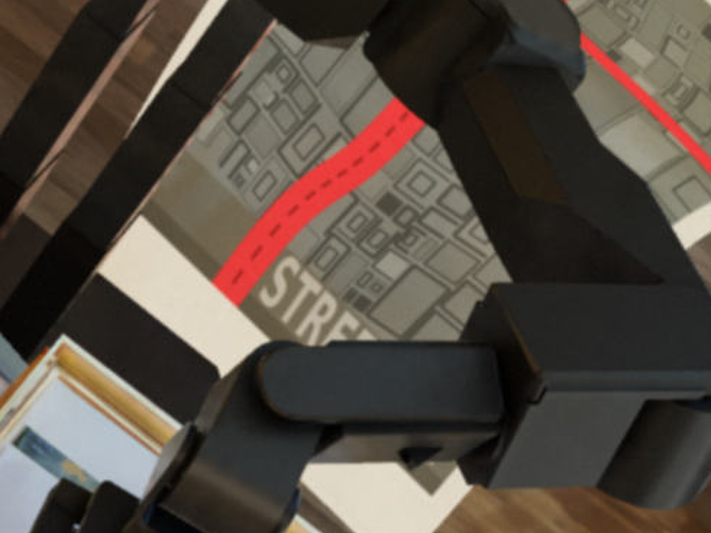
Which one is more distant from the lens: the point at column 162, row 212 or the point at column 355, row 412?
the point at column 162, row 212
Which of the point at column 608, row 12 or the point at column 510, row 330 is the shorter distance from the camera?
the point at column 510, row 330
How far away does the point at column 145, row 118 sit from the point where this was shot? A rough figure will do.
172 cm
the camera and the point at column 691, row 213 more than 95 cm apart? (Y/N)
Y
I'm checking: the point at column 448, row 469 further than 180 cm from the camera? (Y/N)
Y
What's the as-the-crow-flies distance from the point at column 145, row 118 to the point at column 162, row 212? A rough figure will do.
78 cm
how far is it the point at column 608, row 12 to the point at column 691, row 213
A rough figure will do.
31 cm
